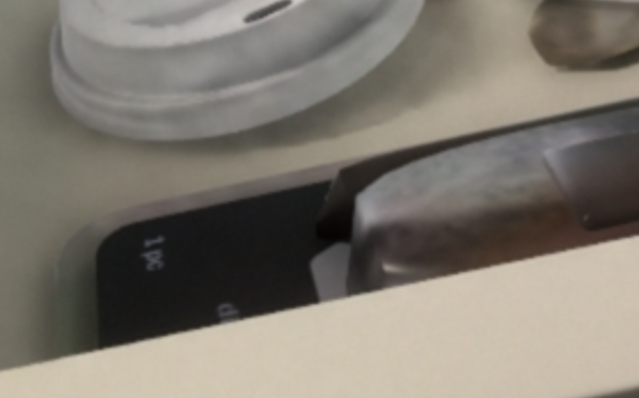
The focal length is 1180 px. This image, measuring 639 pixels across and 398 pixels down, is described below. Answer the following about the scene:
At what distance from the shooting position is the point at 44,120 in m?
0.27

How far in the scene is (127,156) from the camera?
0.25 meters

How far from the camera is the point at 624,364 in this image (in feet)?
0.24

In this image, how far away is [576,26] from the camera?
0.849 ft

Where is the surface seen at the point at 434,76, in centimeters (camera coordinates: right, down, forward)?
(2.6, -2.7, 26.1)

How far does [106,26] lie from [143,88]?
18 millimetres

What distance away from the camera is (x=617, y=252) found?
0.08 meters

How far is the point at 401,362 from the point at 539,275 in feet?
0.04

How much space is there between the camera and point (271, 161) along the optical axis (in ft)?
0.80

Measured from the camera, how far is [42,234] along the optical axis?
234mm

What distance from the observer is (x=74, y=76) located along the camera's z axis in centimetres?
26.4

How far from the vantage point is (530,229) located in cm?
18.2

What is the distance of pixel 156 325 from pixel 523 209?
0.06 m

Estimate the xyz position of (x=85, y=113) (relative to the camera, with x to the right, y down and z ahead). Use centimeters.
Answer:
(-5.2, -1.9, 26.2)

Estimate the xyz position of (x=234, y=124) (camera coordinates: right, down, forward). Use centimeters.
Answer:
(-1.8, -1.6, 24.6)
